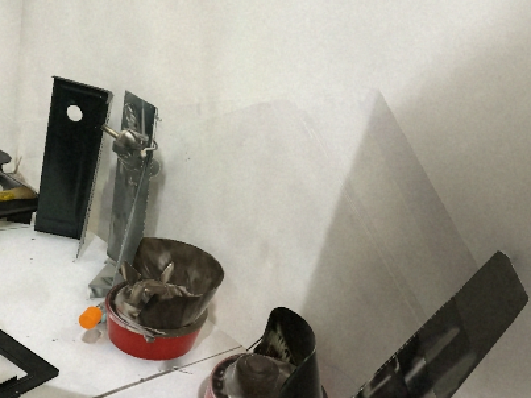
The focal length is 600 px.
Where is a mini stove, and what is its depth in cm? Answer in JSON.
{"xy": [160, 330], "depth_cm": 71.9}
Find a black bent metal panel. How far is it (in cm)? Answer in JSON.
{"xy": [61, 204], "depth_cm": 92.7}
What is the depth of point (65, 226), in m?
0.941
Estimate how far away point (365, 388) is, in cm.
52.3
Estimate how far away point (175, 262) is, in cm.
81.6
